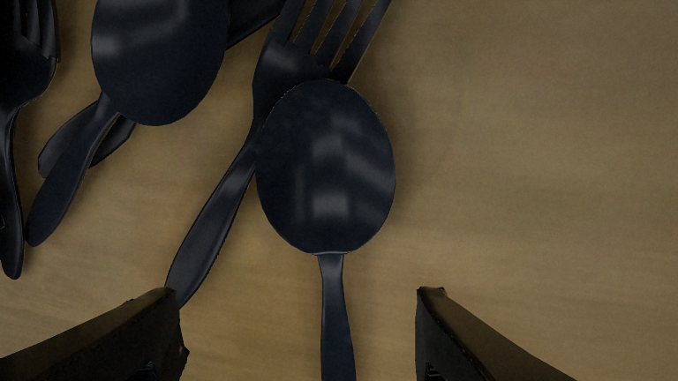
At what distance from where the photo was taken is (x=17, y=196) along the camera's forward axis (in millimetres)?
159

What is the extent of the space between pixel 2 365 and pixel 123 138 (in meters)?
0.105

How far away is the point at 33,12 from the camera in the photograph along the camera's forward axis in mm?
123

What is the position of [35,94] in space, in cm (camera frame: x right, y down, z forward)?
(-9.2, -2.9, 13.5)

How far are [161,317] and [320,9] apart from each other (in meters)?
0.076

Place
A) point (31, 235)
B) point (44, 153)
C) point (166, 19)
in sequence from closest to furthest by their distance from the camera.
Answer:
point (166, 19) < point (44, 153) < point (31, 235)

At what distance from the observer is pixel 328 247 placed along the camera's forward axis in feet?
0.423

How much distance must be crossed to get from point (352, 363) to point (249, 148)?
87mm

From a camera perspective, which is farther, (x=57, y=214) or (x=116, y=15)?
(x=57, y=214)

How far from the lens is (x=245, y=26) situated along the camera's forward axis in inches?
4.49

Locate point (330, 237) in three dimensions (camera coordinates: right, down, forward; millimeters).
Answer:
(-2, 14, 129)

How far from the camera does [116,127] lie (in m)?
0.142

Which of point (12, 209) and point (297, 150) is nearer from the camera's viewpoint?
point (297, 150)

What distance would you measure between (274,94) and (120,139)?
0.061 meters

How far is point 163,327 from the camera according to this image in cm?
7.7

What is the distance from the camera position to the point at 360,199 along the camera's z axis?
12.5 cm

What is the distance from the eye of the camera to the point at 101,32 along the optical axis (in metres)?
0.116

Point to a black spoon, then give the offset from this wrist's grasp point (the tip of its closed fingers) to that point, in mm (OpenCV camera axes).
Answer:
(342, 146), offset (9, -36, 32)
